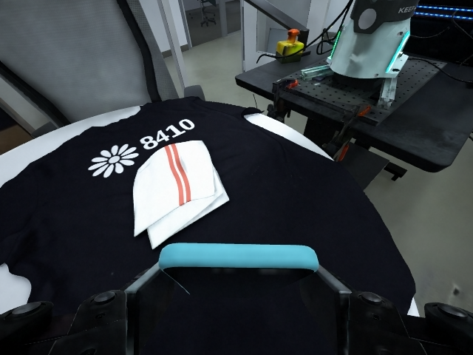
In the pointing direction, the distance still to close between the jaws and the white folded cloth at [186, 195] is 8 inches.
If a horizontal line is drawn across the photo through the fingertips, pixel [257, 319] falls below it.
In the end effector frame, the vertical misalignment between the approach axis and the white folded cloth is 2 inches up.
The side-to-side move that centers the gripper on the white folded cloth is 4 inches to the left.
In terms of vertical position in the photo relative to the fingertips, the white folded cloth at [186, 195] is further up.
